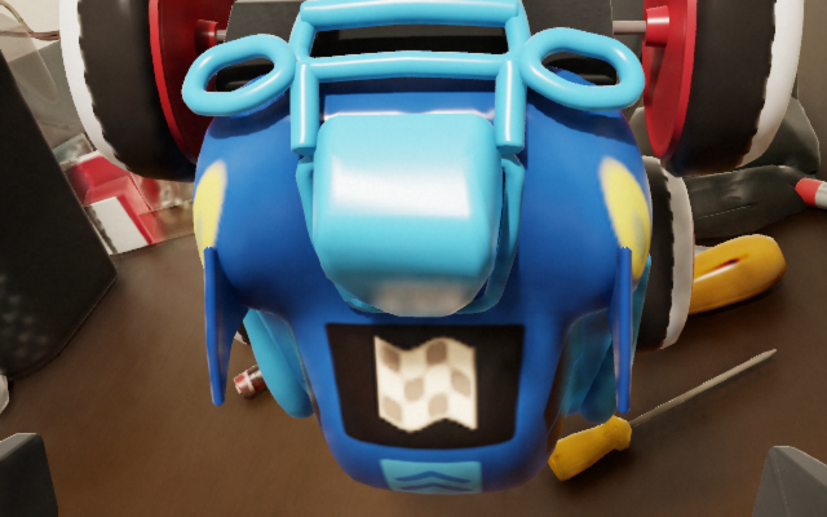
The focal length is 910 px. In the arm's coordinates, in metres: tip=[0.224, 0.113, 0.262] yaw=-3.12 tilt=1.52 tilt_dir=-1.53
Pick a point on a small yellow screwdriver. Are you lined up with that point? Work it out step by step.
Small yellow screwdriver: pixel (583, 450)
Spot straight below the gripper: below the picture
Offset right in the picture: about 0.003 m
Offset up in the picture: about 0.203 m
Picture right, in the arm's axes = (cos(yaw), sin(yaw)) = (cos(-3.12), sin(-3.12)) = (-1.000, -0.022)
Picture up, in the arm's axes = (-sin(yaw), cos(yaw)) = (0.022, -1.000)
Move = offset right * picture right + offset up * picture up = 0.003 * (-1.000, -0.022) + 0.203 * (0.022, -1.000) = (0.001, -0.203) m
Target = tip + move = (0.224, 0.113) + (0.001, -0.203) = (0.225, -0.090) m
Distance to move = sqrt(0.001^2 + (-0.203)^2) = 0.203 m
Lined up (within 0.02 m)? 0.203 >= 0.02, so no
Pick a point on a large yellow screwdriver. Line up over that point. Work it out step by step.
Large yellow screwdriver: pixel (744, 273)
Spot straight below the gripper: below the picture
Offset right in the picture: about 0.095 m
Offset up in the picture: about 0.282 m
Picture right, in the arm's axes = (cos(yaw), sin(yaw)) = (cos(-3.12), sin(-3.12)) = (-1.000, -0.022)
Picture up, in the arm's axes = (-sin(yaw), cos(yaw)) = (0.022, -1.000)
Move = offset right * picture right + offset up * picture up = 0.095 * (-1.000, -0.022) + 0.282 * (0.022, -1.000) = (-0.089, -0.284) m
Target = tip + move = (0.224, 0.113) + (-0.089, -0.284) = (0.135, -0.171) m
Distance to move = sqrt((-0.089)^2 + (-0.284)^2) = 0.298 m
Lined up before moving (within 0.02 m)? 0.298 >= 0.02, so no
